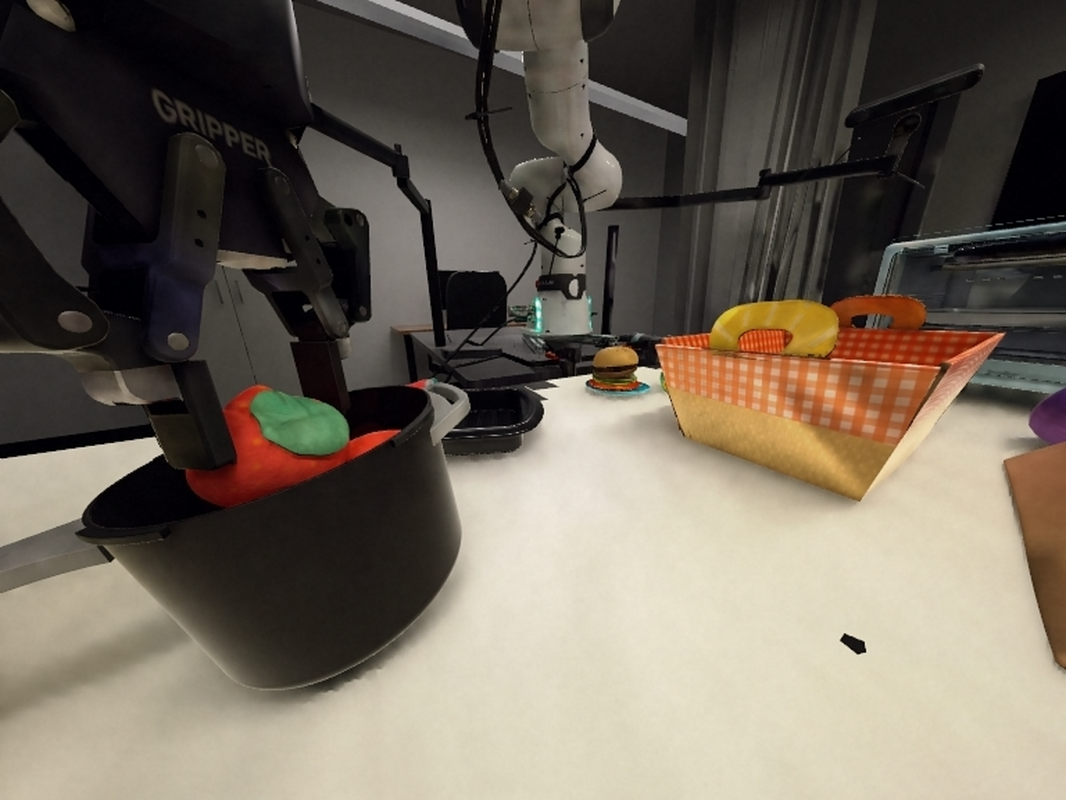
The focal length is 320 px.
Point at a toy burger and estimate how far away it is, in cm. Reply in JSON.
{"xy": [619, 370], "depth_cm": 46.9}
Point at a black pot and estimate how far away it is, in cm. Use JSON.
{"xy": [278, 613], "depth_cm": 9.8}
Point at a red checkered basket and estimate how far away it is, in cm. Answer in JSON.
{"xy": [777, 367], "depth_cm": 22.6}
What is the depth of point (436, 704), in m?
0.11
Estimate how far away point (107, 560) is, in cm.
9.7
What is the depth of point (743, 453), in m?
0.28
